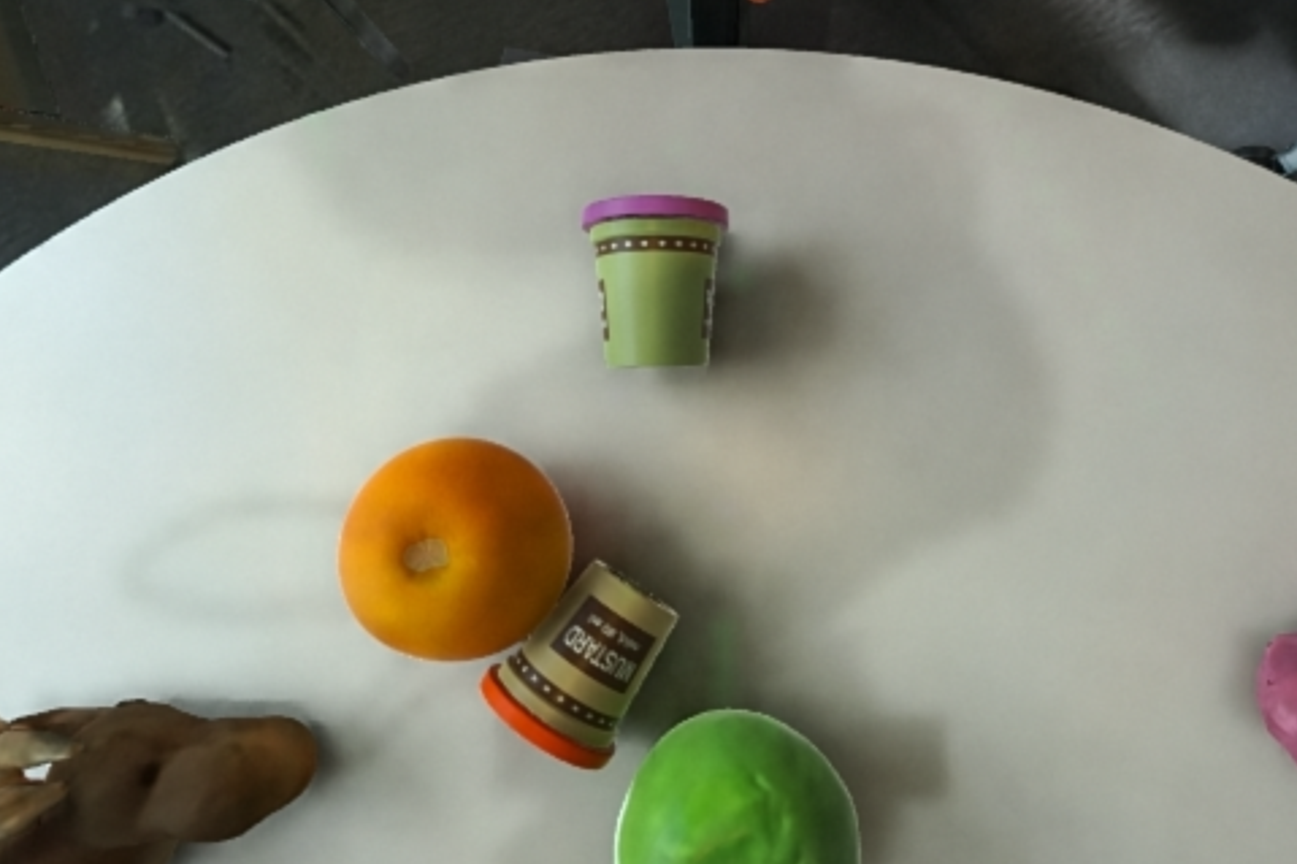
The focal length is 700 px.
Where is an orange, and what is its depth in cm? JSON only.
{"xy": [412, 570], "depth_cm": 21.3}
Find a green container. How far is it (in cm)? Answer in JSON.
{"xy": [659, 283], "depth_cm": 23.3}
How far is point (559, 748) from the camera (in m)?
0.22
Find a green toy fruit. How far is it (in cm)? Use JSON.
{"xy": [773, 822], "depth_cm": 19.7}
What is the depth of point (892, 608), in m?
0.26
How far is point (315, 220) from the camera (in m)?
0.28
